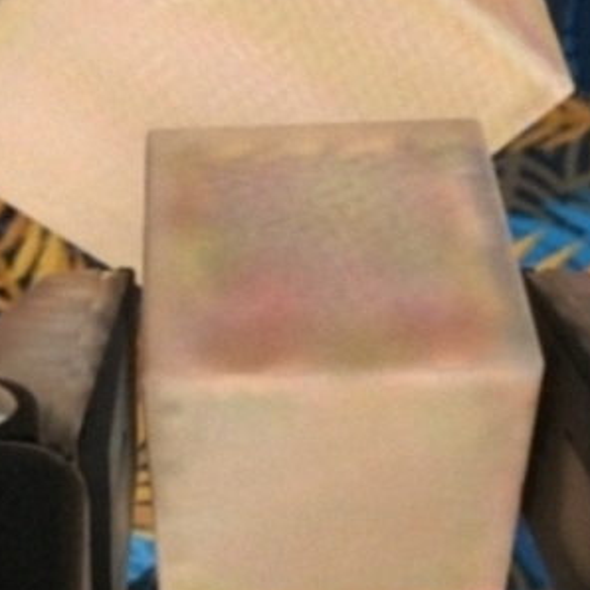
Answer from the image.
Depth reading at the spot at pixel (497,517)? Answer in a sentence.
I'd estimate 4.8 inches.
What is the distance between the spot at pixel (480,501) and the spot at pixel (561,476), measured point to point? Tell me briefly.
Just about 0.4 inches.
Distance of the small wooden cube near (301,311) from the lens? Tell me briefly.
Looks like 4.4 inches.
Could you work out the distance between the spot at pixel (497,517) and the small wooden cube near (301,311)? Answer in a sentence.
It comes to 1.0 inches.
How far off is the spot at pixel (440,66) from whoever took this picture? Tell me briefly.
6.8 inches, roughly.
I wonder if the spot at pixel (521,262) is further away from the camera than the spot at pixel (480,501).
yes
